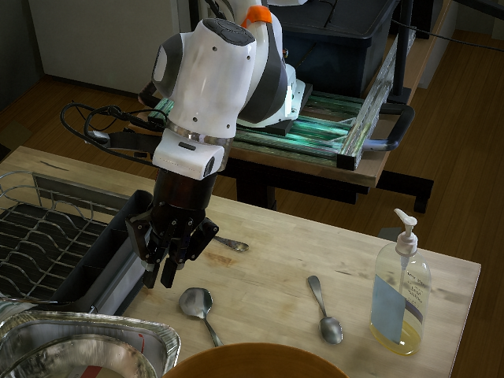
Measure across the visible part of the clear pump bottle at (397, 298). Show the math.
True size ≈ 9.7 cm
Endpoints: (371, 295), (428, 302)
Size in pixels = √((428 − 371)² + (302 − 295)²) = 57 px
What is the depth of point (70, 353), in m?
1.089
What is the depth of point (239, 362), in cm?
99.6
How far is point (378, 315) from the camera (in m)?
1.300
